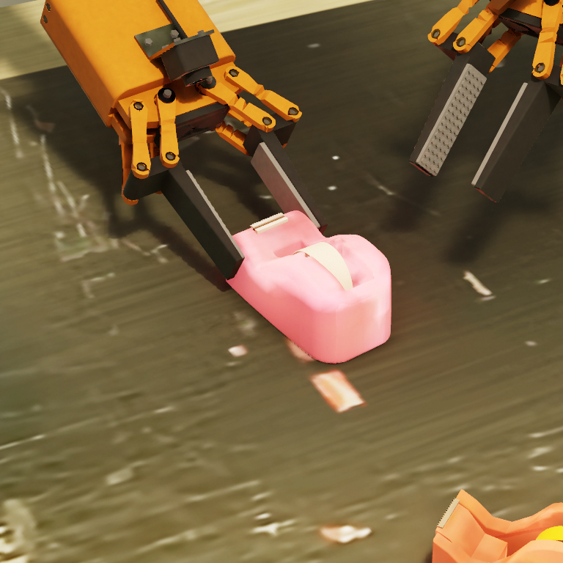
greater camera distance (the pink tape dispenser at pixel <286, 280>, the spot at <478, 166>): The spot at <478, 166>.
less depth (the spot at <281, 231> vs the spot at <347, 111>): The spot at <281, 231>.
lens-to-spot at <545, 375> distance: 92.9 centimetres.
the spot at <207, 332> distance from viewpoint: 95.5 centimetres.
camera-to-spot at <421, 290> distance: 98.9 centimetres.
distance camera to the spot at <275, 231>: 97.2 centimetres.
